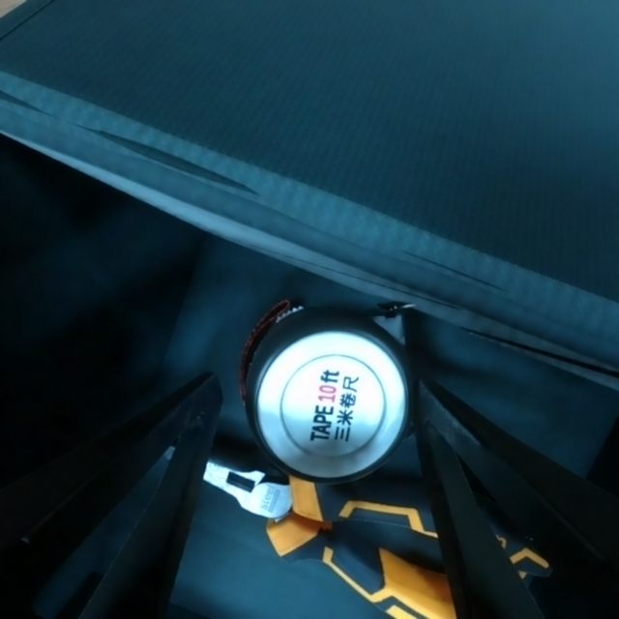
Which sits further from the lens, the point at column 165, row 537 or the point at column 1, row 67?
the point at column 165, row 537

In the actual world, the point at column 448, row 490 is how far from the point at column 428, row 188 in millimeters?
roughly 78 millimetres

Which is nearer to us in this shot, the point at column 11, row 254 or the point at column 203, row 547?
the point at column 11, row 254

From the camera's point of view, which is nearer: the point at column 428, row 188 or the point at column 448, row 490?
the point at column 428, row 188

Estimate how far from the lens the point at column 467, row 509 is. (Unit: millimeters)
roughly 72 millimetres

